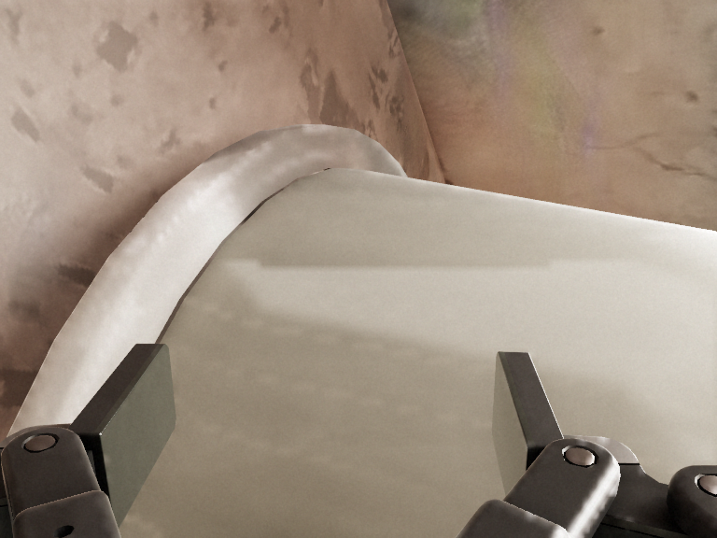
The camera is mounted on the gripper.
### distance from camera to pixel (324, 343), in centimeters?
Depth: 24.6cm.

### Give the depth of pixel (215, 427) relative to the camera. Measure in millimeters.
Depth: 234mm.

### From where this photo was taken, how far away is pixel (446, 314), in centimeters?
Its depth is about 24.9cm.

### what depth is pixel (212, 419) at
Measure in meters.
Roughly 0.236m from the viewpoint.

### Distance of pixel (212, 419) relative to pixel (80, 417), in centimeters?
Looks like 11.0cm.

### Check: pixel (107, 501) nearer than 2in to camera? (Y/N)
N

